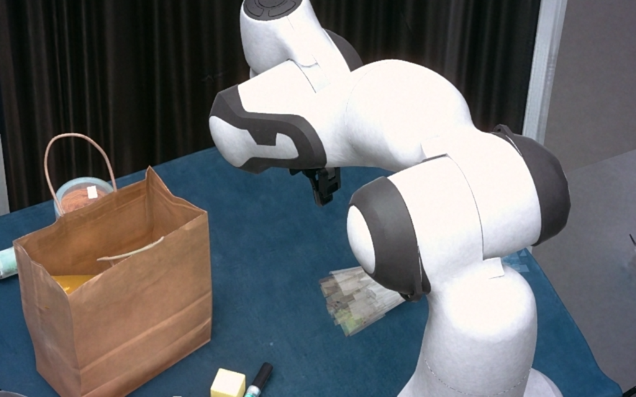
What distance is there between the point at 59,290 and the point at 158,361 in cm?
23.3

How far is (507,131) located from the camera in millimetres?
2133

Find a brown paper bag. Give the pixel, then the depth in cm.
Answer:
(143,312), 271.3 cm

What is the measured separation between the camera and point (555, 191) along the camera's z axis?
2.100m

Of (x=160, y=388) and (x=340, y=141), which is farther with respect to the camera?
(x=160, y=388)

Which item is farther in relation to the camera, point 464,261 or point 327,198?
point 327,198

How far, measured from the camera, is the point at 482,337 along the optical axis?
6.839 ft

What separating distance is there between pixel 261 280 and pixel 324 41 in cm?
56.1

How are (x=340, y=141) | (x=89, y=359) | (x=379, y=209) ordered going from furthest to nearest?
(x=89, y=359), (x=340, y=141), (x=379, y=209)

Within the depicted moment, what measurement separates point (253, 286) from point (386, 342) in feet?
0.643

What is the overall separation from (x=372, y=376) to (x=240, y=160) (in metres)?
0.506

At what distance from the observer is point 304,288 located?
2915 mm

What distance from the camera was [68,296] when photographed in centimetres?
258.7

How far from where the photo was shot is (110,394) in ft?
9.084

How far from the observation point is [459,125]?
6.996 ft

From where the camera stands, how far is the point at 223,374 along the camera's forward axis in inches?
109.39

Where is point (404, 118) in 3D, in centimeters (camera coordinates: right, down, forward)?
(8.2, -7.6, 211.9)

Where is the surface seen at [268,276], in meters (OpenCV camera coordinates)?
(-0.066, 0.104, 2.928)
